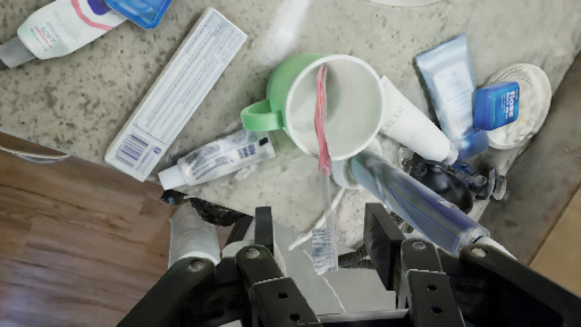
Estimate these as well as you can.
**The length of the white toothpaste box at (151,143) is what? No need to be exact. Spell it out.**
Six inches

**need distance the white tube at (396,124) to the white toothpaste box at (151,143)
No need to be exact. Spell it out.**
Nine inches

**From this vantage point, how far off is the white tube at (396,124)? No need to be exact. Spell it out.**
Fourteen inches

